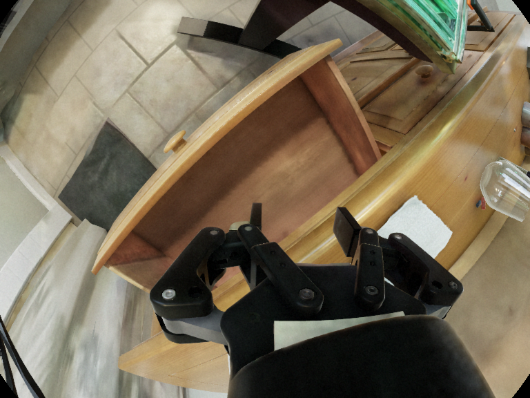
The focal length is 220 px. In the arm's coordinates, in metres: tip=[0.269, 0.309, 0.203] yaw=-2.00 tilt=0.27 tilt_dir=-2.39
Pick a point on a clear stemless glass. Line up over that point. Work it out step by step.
Clear stemless glass: at (498, 180)
Where the gripper would land: (246, 140)
Error right in the picture ≈ 0.352 m
Error up in the picture ≈ 0.039 m, ignoring height (the point only appears below the landing spot because of the viewpoint)
Picture right, in the arm's axes = (cos(yaw), sin(yaw)) = (cos(-2.00), sin(-2.00)) = (-0.416, -0.909)
Picture up, in the arm's axes = (-sin(yaw), cos(yaw)) = (0.909, -0.416)
Move = error right × picture right + error up × picture up = 0.352 × (-0.416, -0.909) + 0.039 × (0.909, -0.416) = (-0.111, -0.336) m
Target = tip + move = (0.269, 0.309) + (-0.111, -0.336) = (0.158, -0.027) m
Length of the move = √((-0.111)² + (-0.336)²) = 0.354 m
Lined up before the move (within 0.02 m)? 0.354 ≥ 0.02, so no
